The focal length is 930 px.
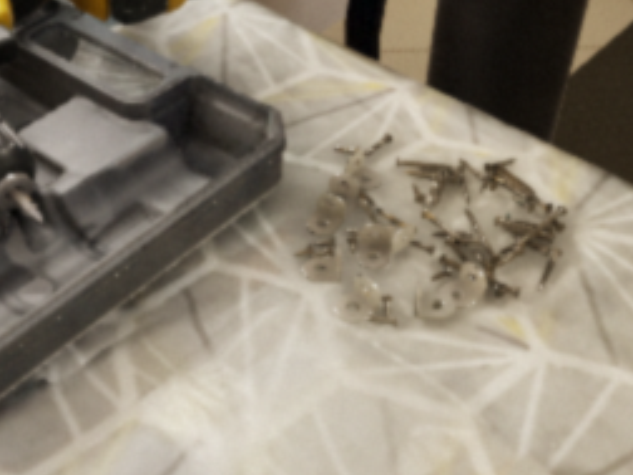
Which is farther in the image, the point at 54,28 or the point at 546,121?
the point at 546,121

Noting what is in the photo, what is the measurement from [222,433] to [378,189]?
0.169 metres

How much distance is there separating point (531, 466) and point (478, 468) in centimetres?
2.1

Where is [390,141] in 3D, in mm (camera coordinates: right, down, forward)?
(41, -53, 518)

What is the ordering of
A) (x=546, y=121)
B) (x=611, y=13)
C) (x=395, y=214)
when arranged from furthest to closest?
(x=611, y=13), (x=546, y=121), (x=395, y=214)

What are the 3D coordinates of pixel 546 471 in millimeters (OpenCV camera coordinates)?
(90, 91, 371)

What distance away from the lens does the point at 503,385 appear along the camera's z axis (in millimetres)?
401

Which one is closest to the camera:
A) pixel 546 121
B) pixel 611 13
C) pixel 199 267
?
pixel 199 267

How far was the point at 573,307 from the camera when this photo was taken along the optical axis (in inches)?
17.13

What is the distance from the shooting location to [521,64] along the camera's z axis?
2.618ft

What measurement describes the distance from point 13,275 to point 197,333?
0.088 meters

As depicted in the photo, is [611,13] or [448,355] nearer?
[448,355]

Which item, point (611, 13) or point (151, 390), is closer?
point (151, 390)

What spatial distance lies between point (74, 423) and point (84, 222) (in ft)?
0.344

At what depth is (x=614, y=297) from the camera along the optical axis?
441mm

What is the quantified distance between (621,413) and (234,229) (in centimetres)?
19.7

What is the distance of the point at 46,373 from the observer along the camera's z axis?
396mm

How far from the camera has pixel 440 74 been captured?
0.847 meters

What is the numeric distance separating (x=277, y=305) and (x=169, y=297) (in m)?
0.050

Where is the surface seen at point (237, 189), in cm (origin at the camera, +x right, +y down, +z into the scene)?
(-3.8, -2.3, 44.3)

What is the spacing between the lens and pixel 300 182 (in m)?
0.493

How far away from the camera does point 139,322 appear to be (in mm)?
418

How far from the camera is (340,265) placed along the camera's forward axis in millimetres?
433
